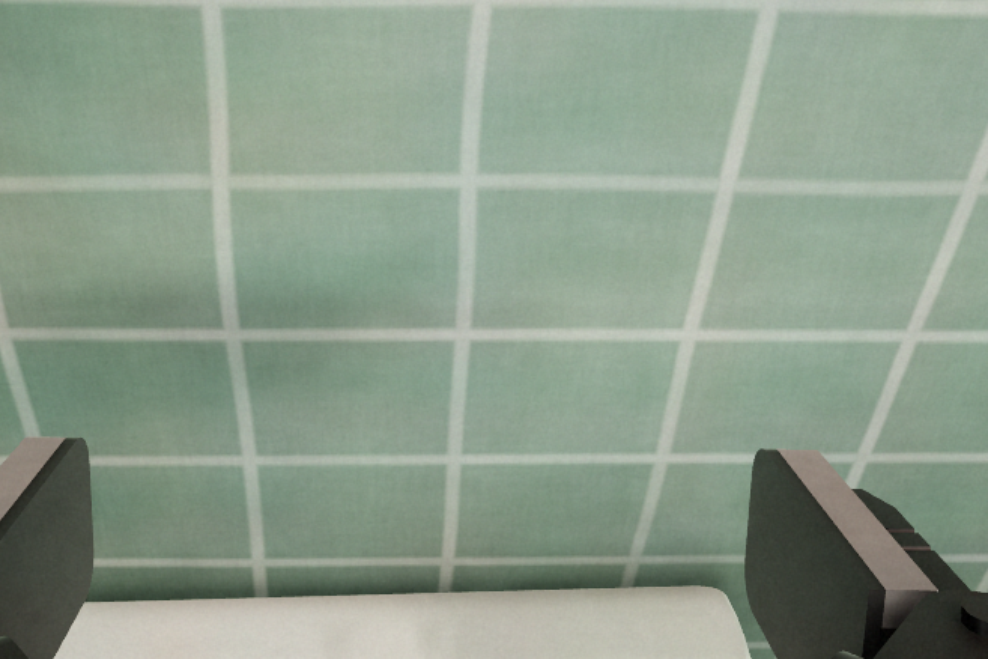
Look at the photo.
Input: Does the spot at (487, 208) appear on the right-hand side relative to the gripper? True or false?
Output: true
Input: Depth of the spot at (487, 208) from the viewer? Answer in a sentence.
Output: I'd say 215mm.
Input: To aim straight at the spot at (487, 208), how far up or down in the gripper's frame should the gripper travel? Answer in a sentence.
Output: I'd say 25mm up.
